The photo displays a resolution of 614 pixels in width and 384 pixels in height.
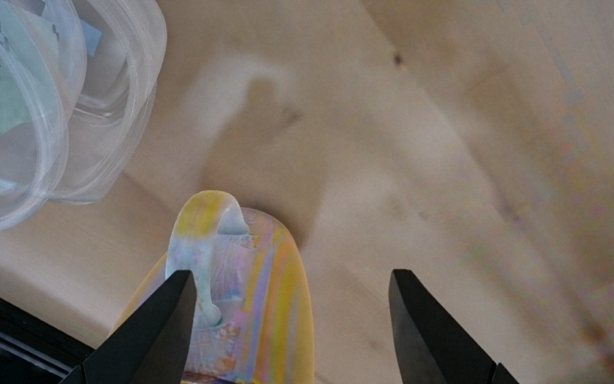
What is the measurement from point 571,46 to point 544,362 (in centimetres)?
22.2

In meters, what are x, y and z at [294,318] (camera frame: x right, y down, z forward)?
(-0.005, 0.051, 0.162)

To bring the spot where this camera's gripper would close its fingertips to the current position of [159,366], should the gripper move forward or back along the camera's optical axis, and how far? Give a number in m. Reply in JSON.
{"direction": "back", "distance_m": 0.024}

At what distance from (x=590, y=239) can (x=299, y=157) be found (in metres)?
0.16

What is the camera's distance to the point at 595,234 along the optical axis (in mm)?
210

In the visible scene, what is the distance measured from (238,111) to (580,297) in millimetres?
225

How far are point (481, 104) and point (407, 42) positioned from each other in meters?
0.04

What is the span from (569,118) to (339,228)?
118 millimetres

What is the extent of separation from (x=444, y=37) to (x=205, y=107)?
106 mm

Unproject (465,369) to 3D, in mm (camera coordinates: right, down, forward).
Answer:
(29, 33, 74)

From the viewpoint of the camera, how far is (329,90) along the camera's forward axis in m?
0.17

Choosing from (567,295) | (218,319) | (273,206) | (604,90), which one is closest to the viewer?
(218,319)

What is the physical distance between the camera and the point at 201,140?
19.4cm

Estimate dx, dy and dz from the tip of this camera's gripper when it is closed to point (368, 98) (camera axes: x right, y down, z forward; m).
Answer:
(0.031, -0.065, 0.066)

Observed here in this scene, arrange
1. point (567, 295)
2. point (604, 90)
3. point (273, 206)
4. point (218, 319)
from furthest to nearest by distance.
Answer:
point (567, 295)
point (273, 206)
point (604, 90)
point (218, 319)

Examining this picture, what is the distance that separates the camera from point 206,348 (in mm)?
132

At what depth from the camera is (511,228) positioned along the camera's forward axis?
0.21 meters

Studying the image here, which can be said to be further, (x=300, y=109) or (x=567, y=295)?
(x=567, y=295)

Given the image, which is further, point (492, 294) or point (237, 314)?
point (492, 294)

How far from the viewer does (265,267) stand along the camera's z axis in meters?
0.17

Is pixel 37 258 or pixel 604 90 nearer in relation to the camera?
pixel 604 90

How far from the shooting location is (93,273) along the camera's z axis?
0.26 m

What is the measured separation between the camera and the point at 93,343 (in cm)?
30.5

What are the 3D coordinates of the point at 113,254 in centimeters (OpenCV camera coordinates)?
(-11.8, 3.8, 24.5)

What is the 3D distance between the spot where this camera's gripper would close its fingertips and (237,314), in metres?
0.05

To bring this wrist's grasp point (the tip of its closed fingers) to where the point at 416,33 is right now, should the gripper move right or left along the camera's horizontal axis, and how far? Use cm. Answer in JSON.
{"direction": "right", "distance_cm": 4.7}

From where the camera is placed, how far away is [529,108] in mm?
173
